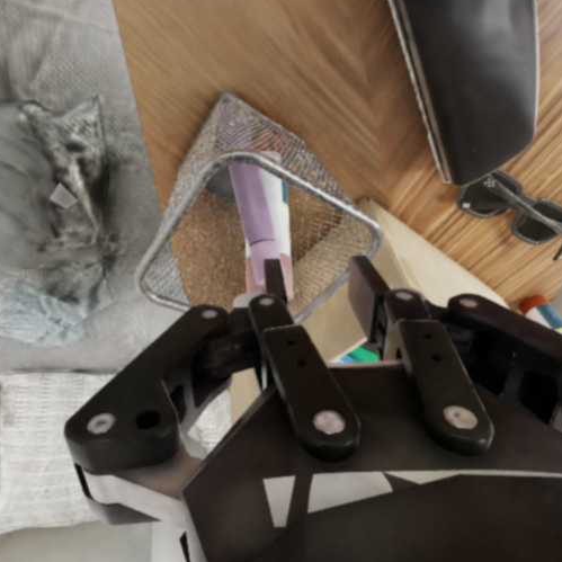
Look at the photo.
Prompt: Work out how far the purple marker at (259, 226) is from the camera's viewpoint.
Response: approx. 20.7 cm

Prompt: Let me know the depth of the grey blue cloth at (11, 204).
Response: approx. 67.1 cm

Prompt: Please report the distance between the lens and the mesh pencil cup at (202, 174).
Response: approx. 15.0 cm

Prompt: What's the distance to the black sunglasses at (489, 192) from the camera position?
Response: approx. 32.0 cm

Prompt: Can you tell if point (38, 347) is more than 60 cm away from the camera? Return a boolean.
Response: true

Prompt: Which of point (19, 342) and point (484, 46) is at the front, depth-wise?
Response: point (484, 46)

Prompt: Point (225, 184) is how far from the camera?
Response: approx. 27.6 cm

